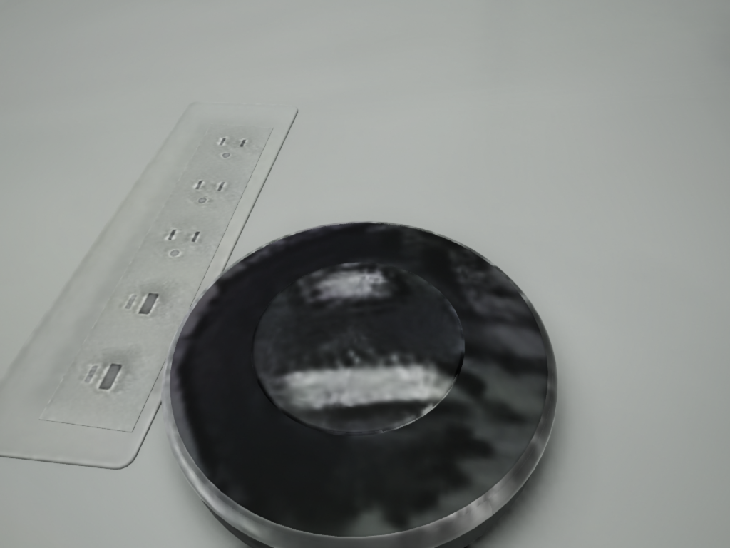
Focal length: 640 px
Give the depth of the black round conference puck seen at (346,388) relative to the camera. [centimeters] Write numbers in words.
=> twenty-one centimetres
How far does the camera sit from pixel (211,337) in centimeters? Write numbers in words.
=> twenty-three centimetres
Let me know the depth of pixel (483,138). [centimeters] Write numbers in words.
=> thirty-six centimetres
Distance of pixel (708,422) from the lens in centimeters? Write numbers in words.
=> twenty-three centimetres
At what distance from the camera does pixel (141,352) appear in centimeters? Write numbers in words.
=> twenty-six centimetres
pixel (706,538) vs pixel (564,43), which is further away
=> pixel (564,43)
